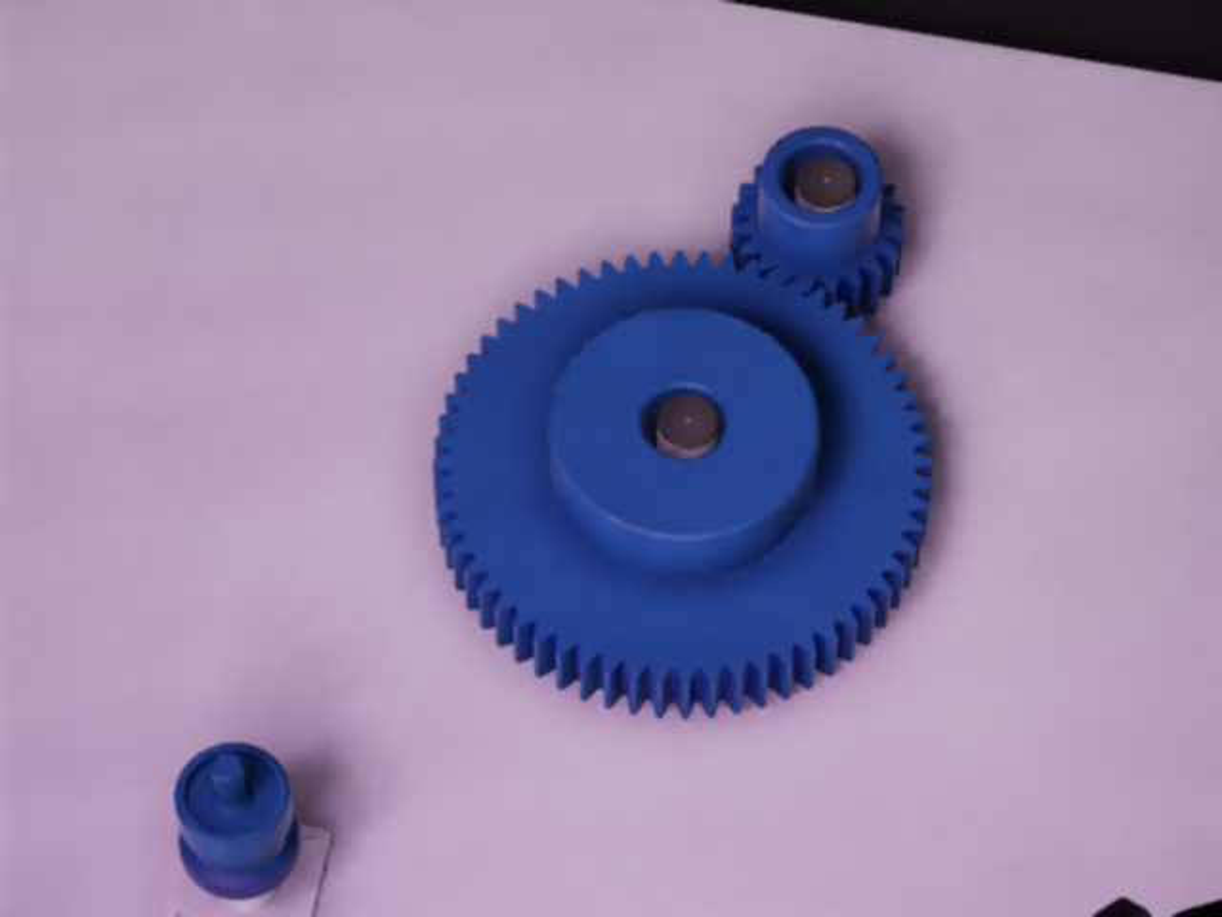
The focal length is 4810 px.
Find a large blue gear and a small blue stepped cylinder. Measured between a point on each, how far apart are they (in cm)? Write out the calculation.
Large blue gear: at (552, 562), depth ≈ 59.5 cm
Small blue stepped cylinder: at (256, 831), depth ≈ 55.8 cm
Gap in the image plane ≈ 4.6 cm
Depth gap = 59.5 - 55.8 = 3.7 cm
Distance = √(gap in the image plane² + depth gap²) = √(4.6² + 3.7²) = 5.9 cm
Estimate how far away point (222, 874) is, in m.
0.57
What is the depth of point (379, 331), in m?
0.62
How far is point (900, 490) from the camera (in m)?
0.60
